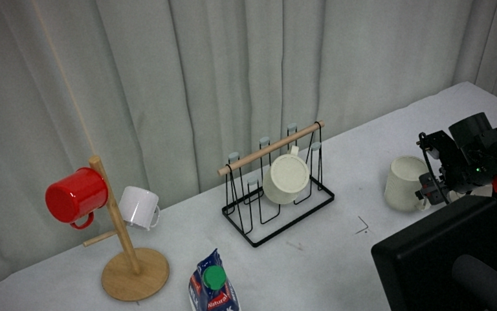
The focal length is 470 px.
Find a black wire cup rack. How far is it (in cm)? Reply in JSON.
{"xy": [255, 179], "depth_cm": 93.1}
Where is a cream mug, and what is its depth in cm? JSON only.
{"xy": [281, 178], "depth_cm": 94.5}
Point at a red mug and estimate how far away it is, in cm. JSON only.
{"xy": [78, 190], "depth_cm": 71.6}
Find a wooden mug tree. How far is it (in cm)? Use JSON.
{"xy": [138, 282], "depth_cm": 93.6}
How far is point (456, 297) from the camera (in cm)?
50.0
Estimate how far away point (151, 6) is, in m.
0.82
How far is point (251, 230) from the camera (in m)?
1.02
